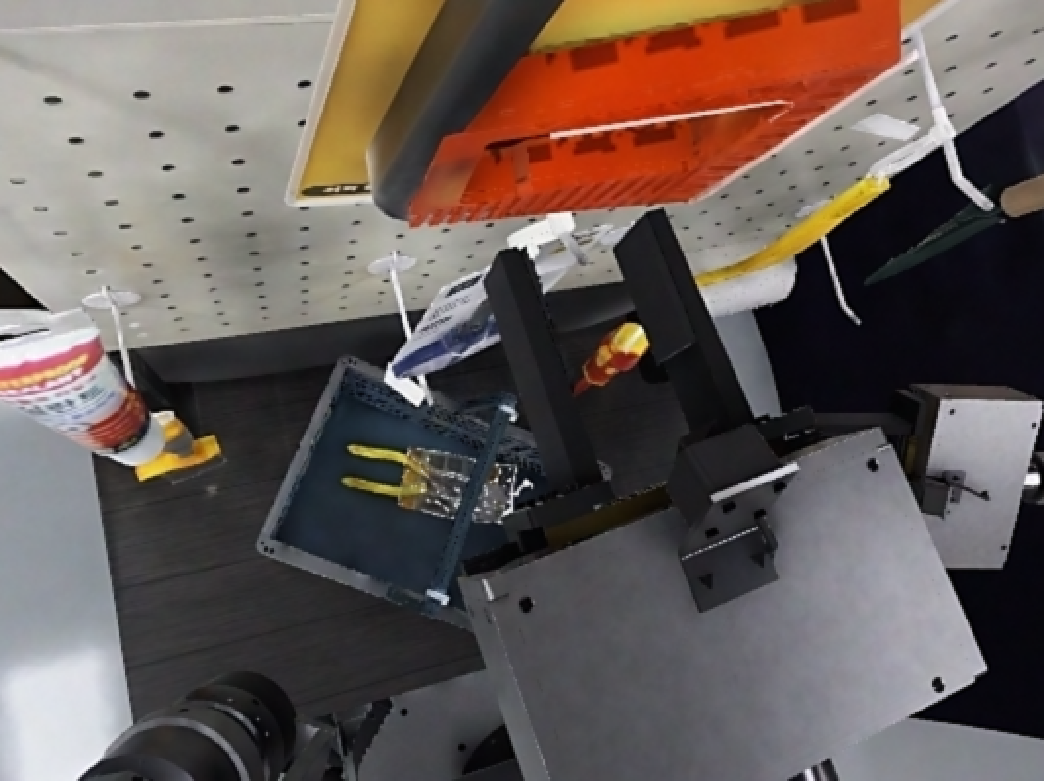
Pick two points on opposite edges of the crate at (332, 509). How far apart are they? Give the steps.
True size ≈ 20.1 cm
Edge pixels: (373, 595), (448, 396)
Size in pixels = √((448 − 373)² + (595 − 396)²) = 213 px
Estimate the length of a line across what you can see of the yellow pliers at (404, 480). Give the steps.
True size ≈ 6.7 cm
Edge pixels: (399, 506), (412, 448)
Size in pixels = √((412 − 399)² + (506 − 448)²) = 59 px
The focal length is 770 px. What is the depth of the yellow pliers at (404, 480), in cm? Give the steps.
Distance from the camera = focal length × true size ÷ size in pixels = 770 × 6.7 ÷ 59 = 87.4 cm
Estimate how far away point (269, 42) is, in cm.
26.7
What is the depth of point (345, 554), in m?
0.86
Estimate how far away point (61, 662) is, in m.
1.38
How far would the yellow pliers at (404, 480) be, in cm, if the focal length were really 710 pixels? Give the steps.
Distance from the camera = focal length × true size ÷ size in pixels = 710 × 6.7 ÷ 59 = 80.6 cm
